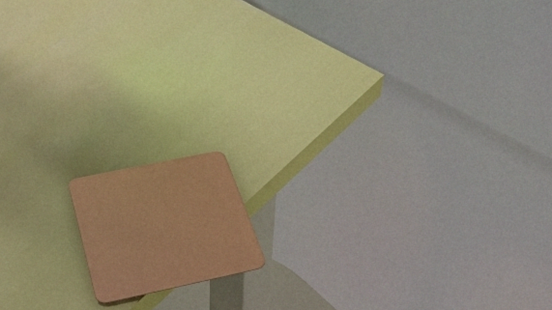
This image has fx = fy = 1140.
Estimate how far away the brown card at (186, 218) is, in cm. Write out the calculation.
Real size: about 9.9 cm
Opposite edges: (82, 242), (244, 206)
Apparent size = sqrt((244 - 82)^2 + (242 - 206)^2) = 166 px
Depth = focal length * real size / apparent size = 1140 * 9.9 / 166 = 68.0 cm
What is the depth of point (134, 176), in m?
0.706
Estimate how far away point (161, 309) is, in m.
1.523
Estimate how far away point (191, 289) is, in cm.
154.3
